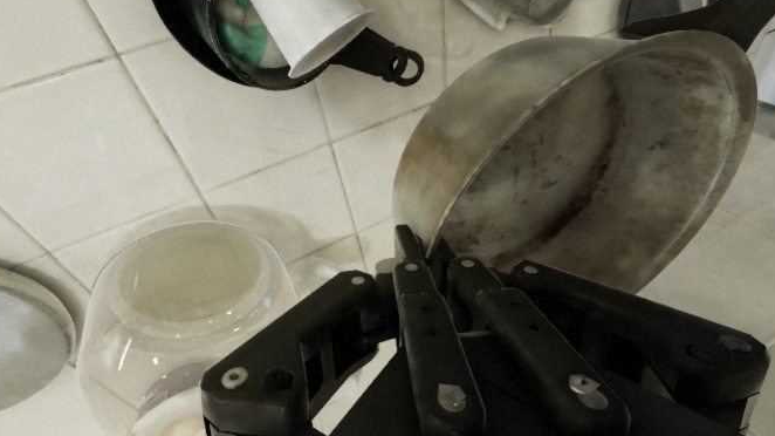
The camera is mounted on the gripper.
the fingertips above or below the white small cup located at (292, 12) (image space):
below
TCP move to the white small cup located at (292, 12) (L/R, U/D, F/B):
5.2cm to the left, 9.8cm up and 2.3cm forward
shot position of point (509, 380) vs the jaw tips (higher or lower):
lower
